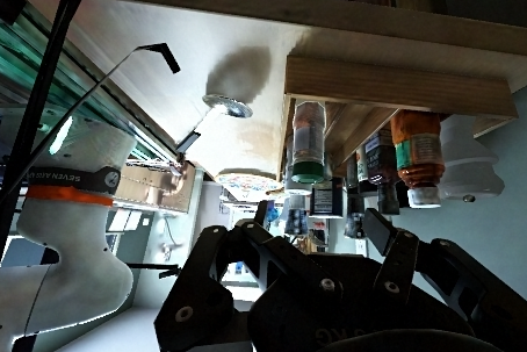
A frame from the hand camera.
Please report the distance between the fingertips and the slotted spoon at pixel 245,114.
=> The slotted spoon at pixel 245,114 is 185 mm away.
Please report the distance between the fingertips and the brown bottle at pixel 425,131.
=> The brown bottle at pixel 425,131 is 155 mm away.
Please report the distance between the fingertips and the container at pixel 307,135.
=> The container at pixel 307,135 is 95 mm away.
Please report the distance between the fingertips and the wooden tray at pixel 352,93.
=> The wooden tray is 127 mm away.
